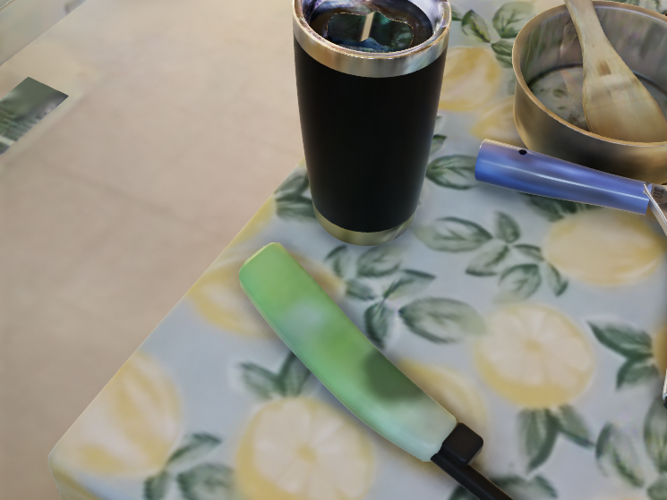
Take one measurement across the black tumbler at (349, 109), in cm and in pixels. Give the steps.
Real size ≈ 8.1 cm
Edge pixels: (298, 107), (436, 113)
Size in the image = sqrt((436 - 298)^2 + (113 - 107)^2) = 138 px
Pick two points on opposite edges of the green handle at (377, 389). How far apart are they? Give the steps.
Real size ≈ 3.6 cm
Edge pixels: (354, 414), (398, 368)
Size in the image = sqrt((398 - 354)^2 + (414 - 368)^2) = 64 px
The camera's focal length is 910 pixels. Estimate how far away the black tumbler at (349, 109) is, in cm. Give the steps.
Distance from the camera = focal length * real size / size in the image = 910 * 8.1 / 138 = 53.4 cm
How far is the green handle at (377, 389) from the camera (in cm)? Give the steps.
Distance from the camera = focal length * real size / size in the image = 910 * 3.6 / 64 = 51.2 cm
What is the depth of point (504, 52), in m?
0.761
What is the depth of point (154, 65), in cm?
179.8
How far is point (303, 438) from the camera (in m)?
0.516
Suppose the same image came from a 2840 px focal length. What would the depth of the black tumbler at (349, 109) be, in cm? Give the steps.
Distance from the camera = focal length * real size / size in the image = 2840 * 8.1 / 138 = 166.7 cm
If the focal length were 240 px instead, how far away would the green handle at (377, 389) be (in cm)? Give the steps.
Distance from the camera = focal length * real size / size in the image = 240 * 3.6 / 64 = 13.5 cm
